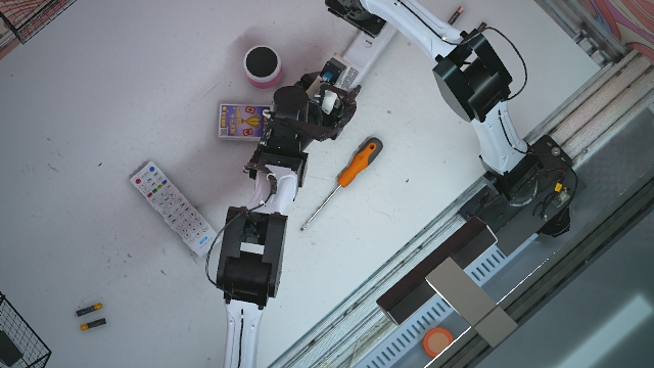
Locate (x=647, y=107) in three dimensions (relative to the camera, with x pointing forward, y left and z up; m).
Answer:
(3.671, -0.534, 0.127)

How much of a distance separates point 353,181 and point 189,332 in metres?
0.369

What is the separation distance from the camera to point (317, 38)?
3718 millimetres

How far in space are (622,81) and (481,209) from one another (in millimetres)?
325

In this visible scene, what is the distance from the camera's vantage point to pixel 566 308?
11.815ft

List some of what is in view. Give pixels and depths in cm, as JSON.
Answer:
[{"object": "white remote control", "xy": [150, 184], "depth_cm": 365.6}, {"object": "black wire basket", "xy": [13, 28], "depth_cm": 326.7}]

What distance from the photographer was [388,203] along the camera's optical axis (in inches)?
143.63

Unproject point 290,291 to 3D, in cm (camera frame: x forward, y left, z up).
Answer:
(362.2, 6.0, -17.7)

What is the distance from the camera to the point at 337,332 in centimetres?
360.7

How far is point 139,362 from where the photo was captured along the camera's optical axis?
360.7 cm

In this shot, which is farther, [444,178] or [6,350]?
[444,178]

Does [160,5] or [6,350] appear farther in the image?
[160,5]

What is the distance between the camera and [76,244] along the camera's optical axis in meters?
3.656

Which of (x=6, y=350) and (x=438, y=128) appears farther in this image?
(x=438, y=128)

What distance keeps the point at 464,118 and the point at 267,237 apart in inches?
13.67

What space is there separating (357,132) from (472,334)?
109.4cm

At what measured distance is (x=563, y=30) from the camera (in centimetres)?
372.4

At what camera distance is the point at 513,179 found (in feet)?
11.518
